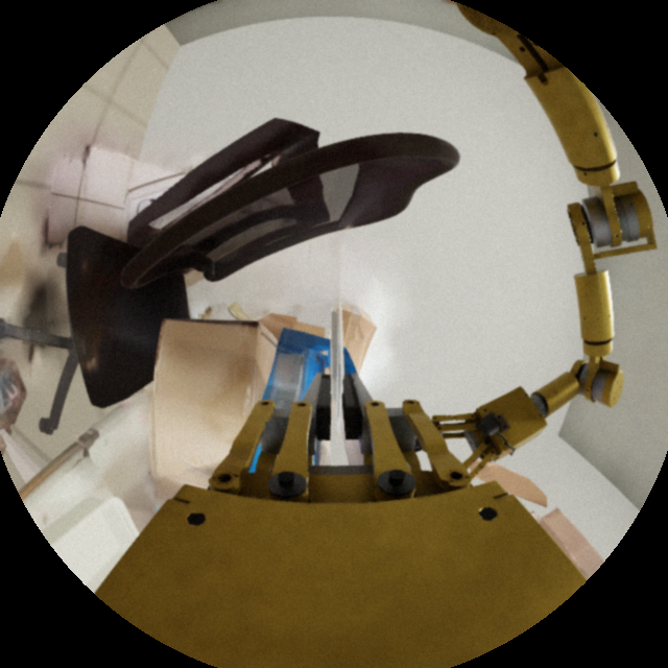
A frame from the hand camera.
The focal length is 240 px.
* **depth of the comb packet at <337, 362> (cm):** 17
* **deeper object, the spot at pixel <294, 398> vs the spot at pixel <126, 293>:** spot at pixel <126, 293>
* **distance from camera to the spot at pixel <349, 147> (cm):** 23
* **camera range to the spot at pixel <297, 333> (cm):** 49
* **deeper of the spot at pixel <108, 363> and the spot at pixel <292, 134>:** spot at pixel <108, 363>
